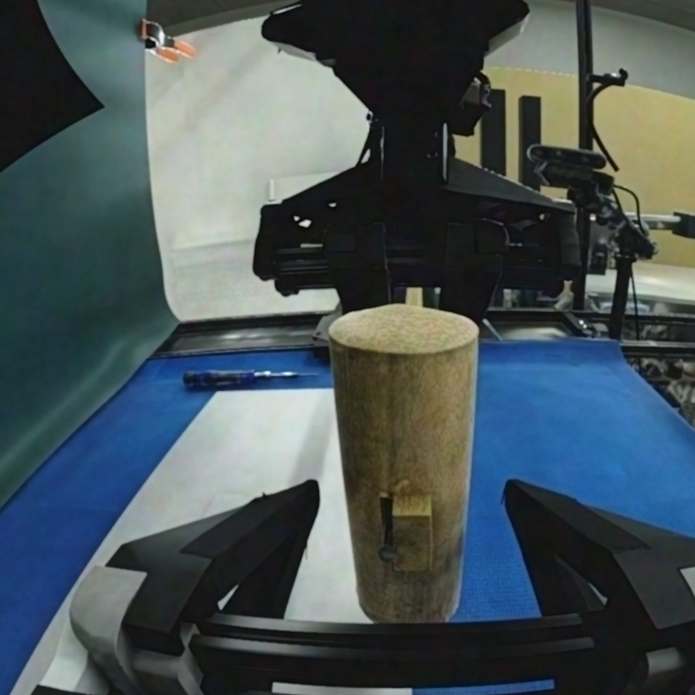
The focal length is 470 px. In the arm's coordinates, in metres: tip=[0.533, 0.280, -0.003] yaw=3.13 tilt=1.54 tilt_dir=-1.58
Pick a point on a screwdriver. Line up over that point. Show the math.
Screwdriver: pixel (212, 378)
Spot straight below the gripper: (412, 510)
Error right in the image ≈ -0.246 m
Error up in the image ≈ 0.361 m
Image right, in the arm's axes = (cos(yaw), sin(yaw)) = (cos(3.13), sin(3.13)) = (-1.000, 0.012)
Image up, in the arm's axes = (-sin(yaw), cos(yaw)) = (-0.012, -1.000)
Move = error right × image right + error up × image up = -0.246 × (-1.000, 0.012) + 0.361 × (-0.012, -1.000) = (0.242, -0.364) m
Goal = tip + move = (0.533, 0.280) + (0.242, -0.364) = (0.775, -0.084) m
Distance to move = √(0.242² + (-0.364)²) = 0.437 m
Lined up before moving (within 0.02 m)? 0.437 ≥ 0.02, so no
